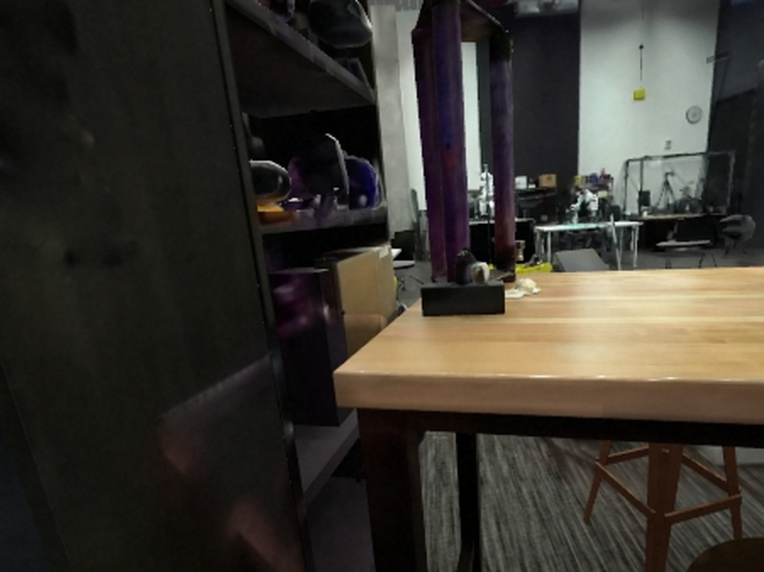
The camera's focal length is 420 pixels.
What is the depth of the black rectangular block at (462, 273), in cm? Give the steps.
Physical span ≈ 8.8 cm
Edges: (462, 250), (462, 314)
Apparent span = 314 - 250 = 64 px
Distance from the camera = focal length · physical span / apparent span = 420 · 8.8 / 64 = 57.8 cm
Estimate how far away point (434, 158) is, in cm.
73.3
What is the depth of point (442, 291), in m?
0.581
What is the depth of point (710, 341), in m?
0.423
